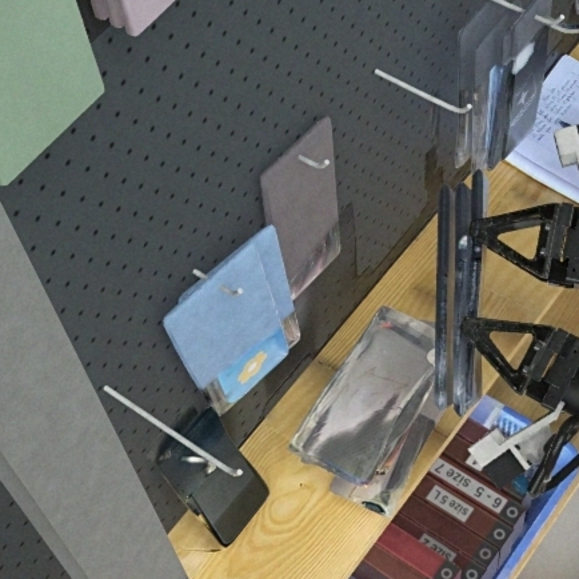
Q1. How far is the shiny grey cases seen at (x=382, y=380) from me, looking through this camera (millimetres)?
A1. Measured from the camera, the shiny grey cases seen at (x=382, y=380) is 1246 millimeters away.

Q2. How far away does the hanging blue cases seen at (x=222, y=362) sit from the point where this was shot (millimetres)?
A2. Looking through the camera, the hanging blue cases seen at (x=222, y=362) is about 1115 millimeters away.

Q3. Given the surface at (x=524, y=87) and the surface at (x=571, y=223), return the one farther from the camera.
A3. Seen from the camera, of the surface at (x=524, y=87) and the surface at (x=571, y=223) the further one is the surface at (x=524, y=87).

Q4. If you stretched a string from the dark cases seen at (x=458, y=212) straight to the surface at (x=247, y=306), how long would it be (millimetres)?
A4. distance from the dark cases seen at (x=458, y=212) to the surface at (x=247, y=306) is roughly 201 millimeters

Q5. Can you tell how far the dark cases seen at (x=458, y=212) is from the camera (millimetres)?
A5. Measured from the camera, the dark cases seen at (x=458, y=212) is 1043 millimeters away.

